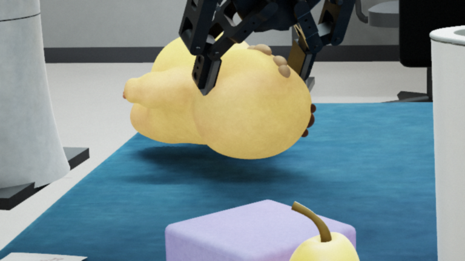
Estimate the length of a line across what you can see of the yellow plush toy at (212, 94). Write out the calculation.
Real size ≈ 16.5 cm
Opposite edges: (126, 81), (315, 111)
Size in pixels = sqrt((315 - 126)^2 + (111 - 81)^2) = 191 px
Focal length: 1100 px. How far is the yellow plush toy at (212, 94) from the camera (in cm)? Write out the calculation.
Distance from the camera = focal length * real size / size in pixels = 1100 * 16.5 / 191 = 95.0 cm
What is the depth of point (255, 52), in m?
0.905
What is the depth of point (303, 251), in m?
0.438
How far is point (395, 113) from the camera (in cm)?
116.7
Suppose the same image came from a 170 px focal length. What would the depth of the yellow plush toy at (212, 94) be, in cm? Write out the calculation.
Distance from the camera = focal length * real size / size in pixels = 170 * 16.5 / 191 = 14.7 cm
